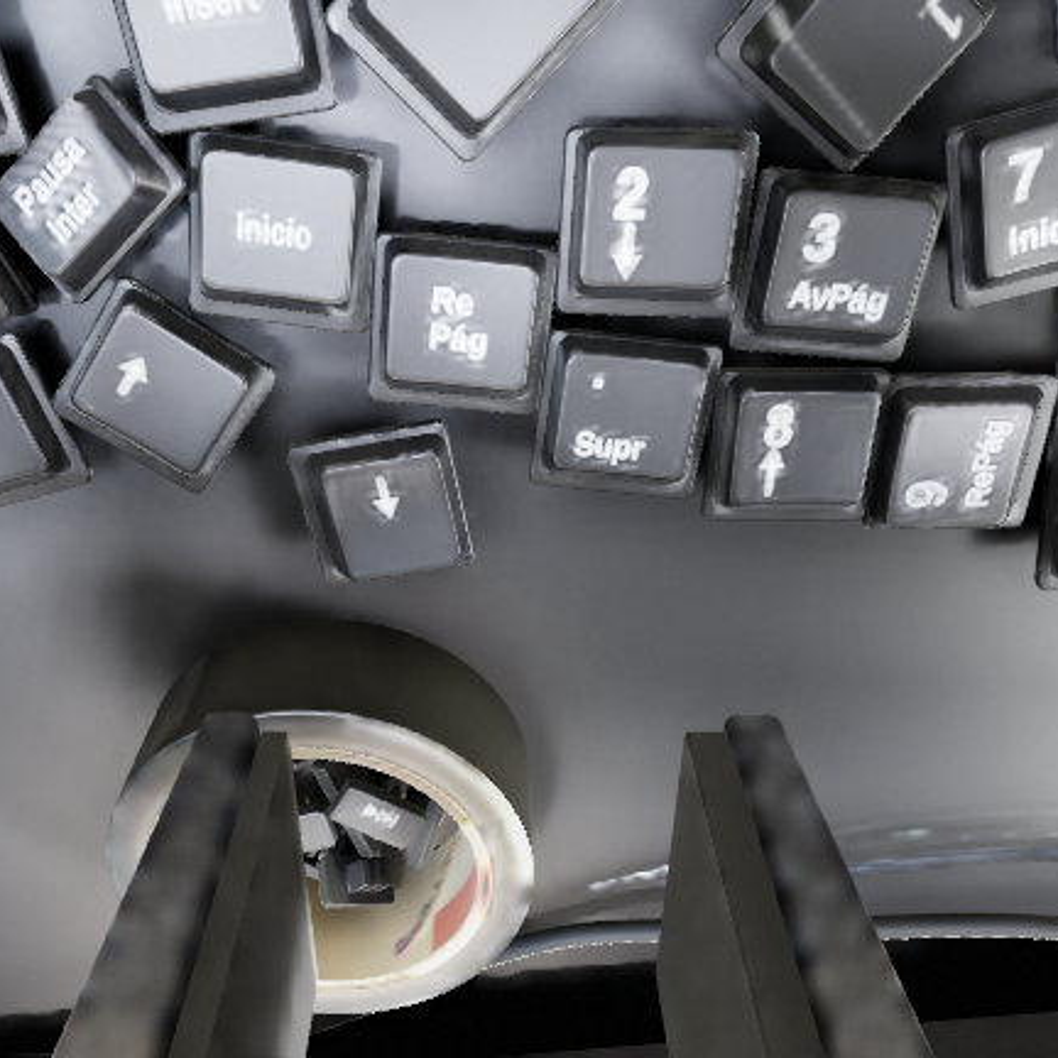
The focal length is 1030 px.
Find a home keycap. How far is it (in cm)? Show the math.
Position in the image: (312, 260)
Edges: (188, 220), (374, 241)
Size in the image = √((374 - 188)² + (241 - 220)²) = 187 px
Actual size ≈ 1.8 cm
Distance from the camera = focal length · actual size / size in the image = 1030 · 1.8 / 187 = 9.9 cm
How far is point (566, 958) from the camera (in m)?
0.159
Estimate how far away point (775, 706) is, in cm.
13.5
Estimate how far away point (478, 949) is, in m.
0.130
